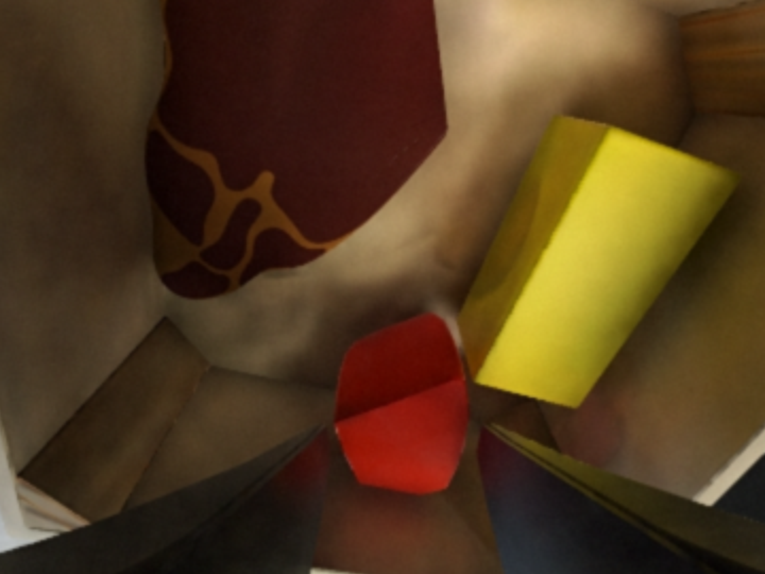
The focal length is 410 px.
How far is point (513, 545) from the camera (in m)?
0.08
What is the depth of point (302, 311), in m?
0.12
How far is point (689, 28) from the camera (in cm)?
8.7
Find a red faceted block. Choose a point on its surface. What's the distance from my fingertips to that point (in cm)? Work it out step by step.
Where the fingertips would meet: at (404, 438), depth ~ 10.2 cm
Red faceted block: at (394, 415), depth ~ 9.2 cm
Ahead = object depth - fingertip depth = 9.2 - 10.2 = -1.0 cm
Right of the fingertips ~ -0.3 cm
Down from the fingertips ~ -0.8 cm
Straight-line distance = sqrt(ahead**2 + right**2 + down**2) = sqrt((-1.0)**2 + (-0.3)**2 + (-0.8)**2) = 1.3 cm
